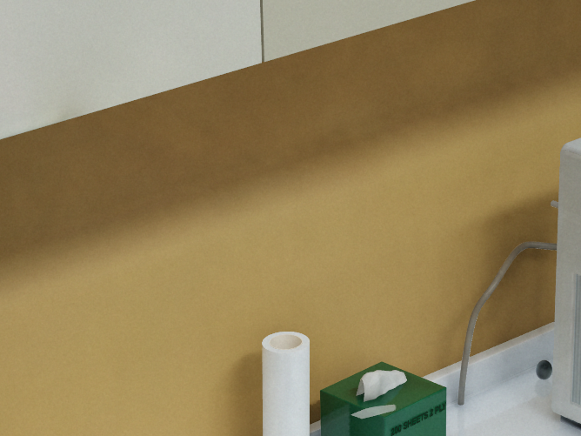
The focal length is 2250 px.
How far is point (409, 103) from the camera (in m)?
2.814
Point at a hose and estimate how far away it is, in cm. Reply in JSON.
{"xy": [509, 261], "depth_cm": 296.2}
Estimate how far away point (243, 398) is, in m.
2.799
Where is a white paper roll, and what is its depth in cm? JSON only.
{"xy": [295, 420], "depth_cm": 274.4}
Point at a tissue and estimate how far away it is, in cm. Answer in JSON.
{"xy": [387, 378], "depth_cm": 281.6}
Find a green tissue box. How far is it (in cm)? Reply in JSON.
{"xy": [381, 435], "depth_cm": 277.0}
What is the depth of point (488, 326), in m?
3.061
